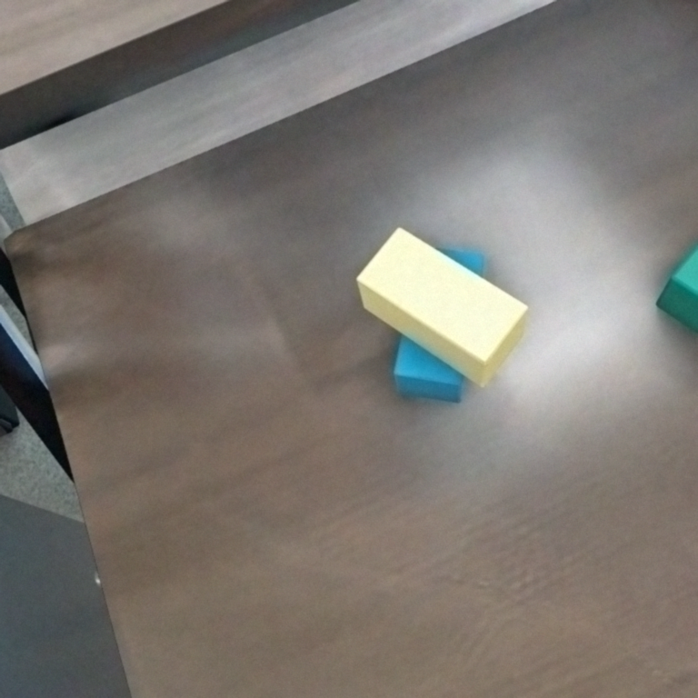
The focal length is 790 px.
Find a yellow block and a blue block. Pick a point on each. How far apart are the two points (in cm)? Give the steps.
Yellow block: pixel (482, 323), depth ≈ 29.3 cm
Blue block: pixel (413, 381), depth ≈ 32.3 cm
Difference across the image ≈ 3.2 cm
Depth difference = 32.3 - 29.3 = 3.0 cm
Straight-line distance = sqrt(difference across the image^2 + depth difference^2) = sqrt(3.2^2 + 3.0^2) = 4.4 cm
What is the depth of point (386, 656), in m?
0.308
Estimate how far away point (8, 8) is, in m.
0.282
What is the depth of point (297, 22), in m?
0.289
